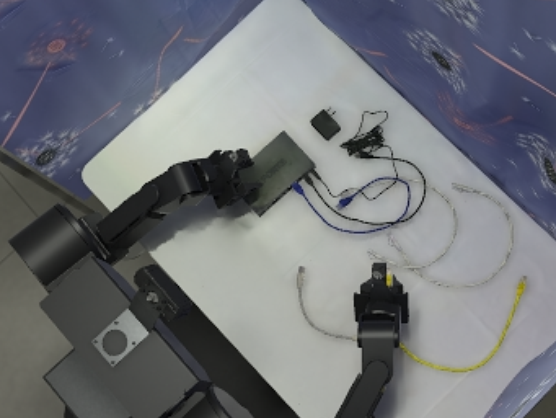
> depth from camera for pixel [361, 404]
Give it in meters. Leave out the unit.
1.72
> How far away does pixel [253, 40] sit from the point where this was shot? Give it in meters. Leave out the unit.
2.10
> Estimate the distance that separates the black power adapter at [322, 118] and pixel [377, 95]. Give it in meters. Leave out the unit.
0.13
